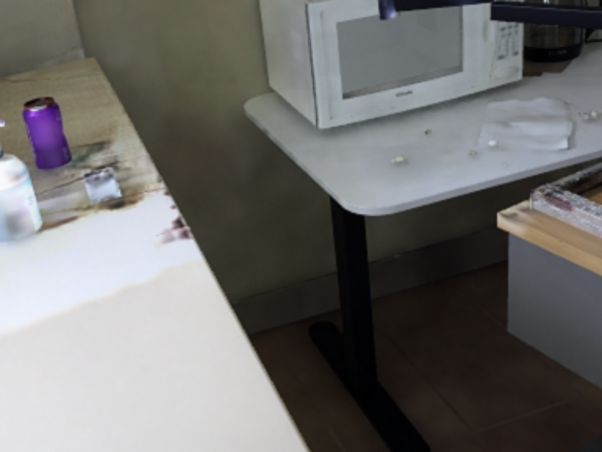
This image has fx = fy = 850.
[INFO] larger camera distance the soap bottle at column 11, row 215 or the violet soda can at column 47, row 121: violet soda can
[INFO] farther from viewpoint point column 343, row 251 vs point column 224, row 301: point column 343, row 251
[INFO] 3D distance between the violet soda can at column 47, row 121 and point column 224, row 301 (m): 0.59
